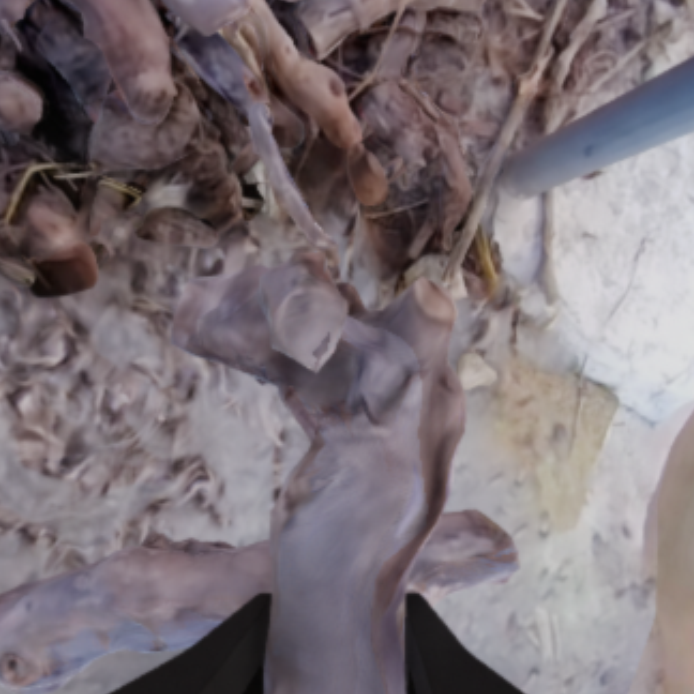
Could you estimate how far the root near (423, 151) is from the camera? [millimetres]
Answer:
Depth: 621mm.
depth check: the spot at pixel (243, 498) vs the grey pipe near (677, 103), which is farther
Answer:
The farther one is the spot at pixel (243, 498).
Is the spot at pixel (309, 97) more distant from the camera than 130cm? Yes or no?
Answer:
no
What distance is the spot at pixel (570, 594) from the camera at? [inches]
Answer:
About 29.6in.
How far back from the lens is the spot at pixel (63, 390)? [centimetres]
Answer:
Depth: 58.3cm.
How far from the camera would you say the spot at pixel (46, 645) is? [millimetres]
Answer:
Close to 277mm.
